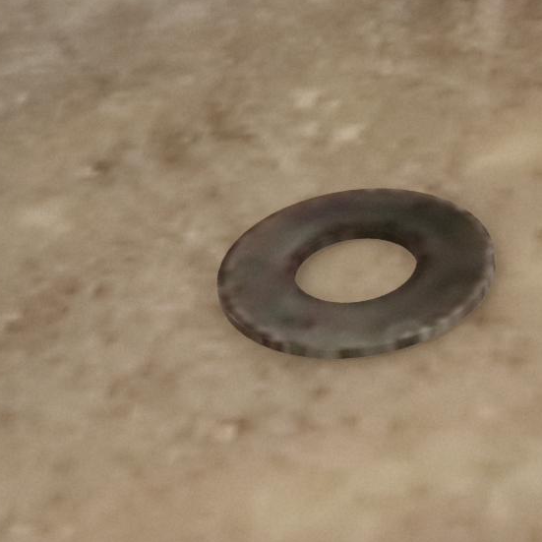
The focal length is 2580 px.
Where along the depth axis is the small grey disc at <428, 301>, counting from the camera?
50.5 centimetres
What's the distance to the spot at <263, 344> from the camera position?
50.4 centimetres
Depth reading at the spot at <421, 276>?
51.2 centimetres
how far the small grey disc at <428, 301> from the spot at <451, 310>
0.6 centimetres
